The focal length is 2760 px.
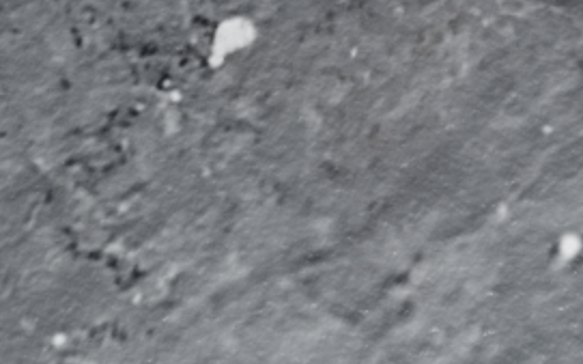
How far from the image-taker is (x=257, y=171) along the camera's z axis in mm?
619

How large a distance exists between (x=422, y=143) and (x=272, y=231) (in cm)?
3.9

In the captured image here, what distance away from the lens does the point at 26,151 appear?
2.051ft

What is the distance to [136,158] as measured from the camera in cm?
62.3

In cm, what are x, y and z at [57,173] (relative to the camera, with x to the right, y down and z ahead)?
(-5.3, -0.2, 62.3)

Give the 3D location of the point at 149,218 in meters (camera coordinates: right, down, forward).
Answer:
(-0.032, 0.008, 0.618)

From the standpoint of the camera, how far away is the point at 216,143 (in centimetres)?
62.2

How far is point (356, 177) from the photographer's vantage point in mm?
617

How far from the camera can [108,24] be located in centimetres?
63.2

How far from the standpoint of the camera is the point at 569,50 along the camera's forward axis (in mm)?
622

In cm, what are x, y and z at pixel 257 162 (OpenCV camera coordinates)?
(-0.8, -0.4, 62.0)

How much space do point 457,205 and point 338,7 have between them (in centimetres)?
5.4

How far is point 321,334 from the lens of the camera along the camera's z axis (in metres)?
0.607

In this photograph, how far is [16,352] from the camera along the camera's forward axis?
2.007 feet

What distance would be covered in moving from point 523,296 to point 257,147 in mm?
69

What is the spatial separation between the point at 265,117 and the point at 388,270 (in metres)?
0.045
